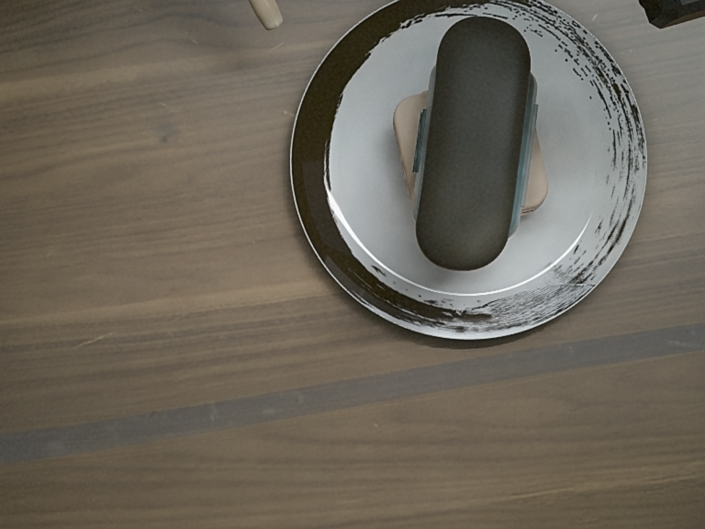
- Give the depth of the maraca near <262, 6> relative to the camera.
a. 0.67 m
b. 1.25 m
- b.
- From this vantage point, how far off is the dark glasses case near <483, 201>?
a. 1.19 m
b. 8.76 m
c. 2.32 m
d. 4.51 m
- a.
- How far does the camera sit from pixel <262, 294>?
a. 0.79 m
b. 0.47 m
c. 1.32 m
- c.
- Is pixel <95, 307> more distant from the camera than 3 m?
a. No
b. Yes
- a.
